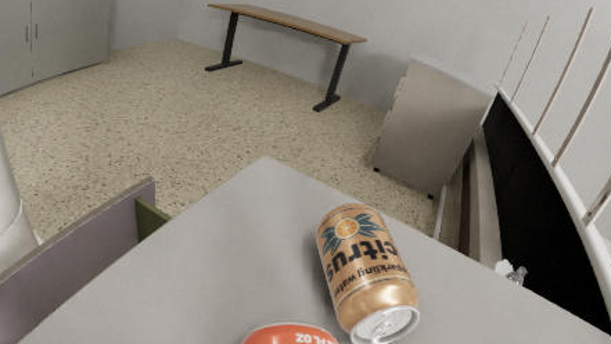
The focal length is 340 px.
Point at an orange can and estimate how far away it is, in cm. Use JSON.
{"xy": [363, 297], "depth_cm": 22.5}
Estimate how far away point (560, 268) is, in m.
0.723
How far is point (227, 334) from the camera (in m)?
0.231
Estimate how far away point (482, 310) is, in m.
0.319
